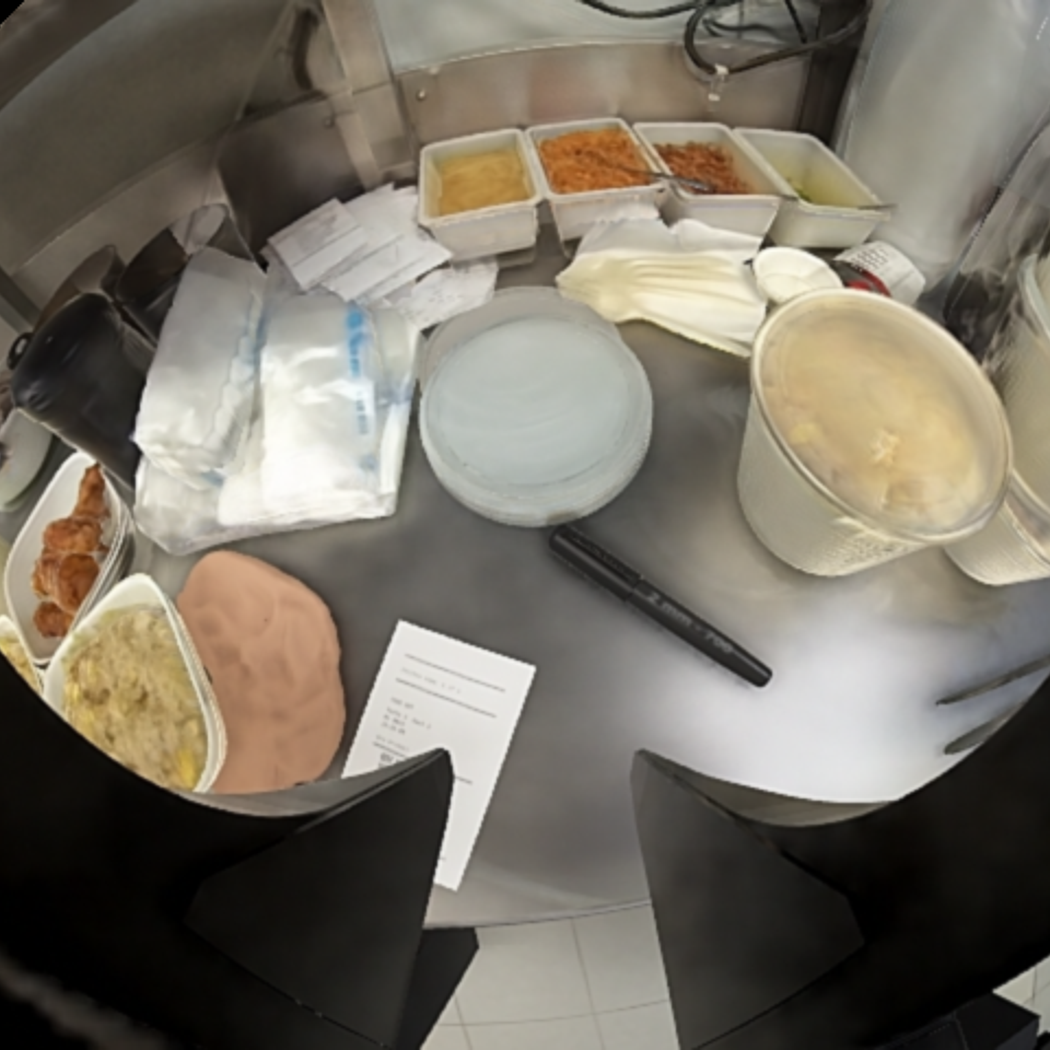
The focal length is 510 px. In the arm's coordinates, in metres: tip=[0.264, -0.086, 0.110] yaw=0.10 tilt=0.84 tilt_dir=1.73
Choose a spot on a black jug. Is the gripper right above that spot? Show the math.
Black jug: at (95, 368)
Where the gripper would land: (567, 744)
Error right in the image ~ -0.294 m
Error up in the image ~ 0.189 m
Image right, in the arm's axes = (cos(yaw), sin(yaw)) = (cos(0.10), sin(0.10)) = (0.995, 0.100)
Image up, in the arm's axes = (-sin(yaw), cos(yaw)) = (-0.100, 0.995)
Move = error right * image right + error up * image up = -0.294 * (0.995, 0.100) + 0.189 * (-0.100, 0.995) = (-0.311, 0.159) m
Target = tip + move = (0.264, -0.086) + (-0.311, 0.159) = (-0.047, 0.073) m
Distance to move = sqrt((-0.311)**2 + 0.159**2) = 0.349 m
Lined up (within 0.02 m)? 0.349 >= 0.02, so no
